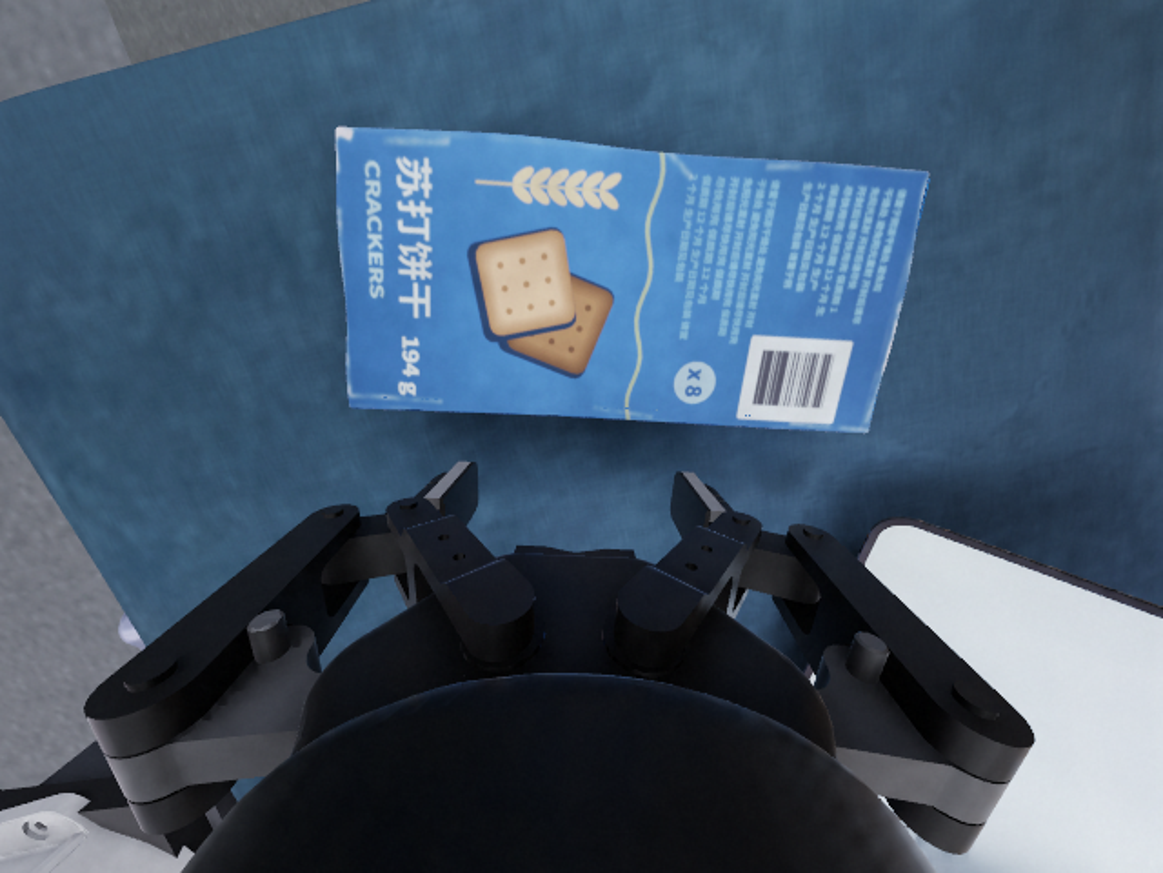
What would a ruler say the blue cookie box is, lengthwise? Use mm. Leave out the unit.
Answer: 212
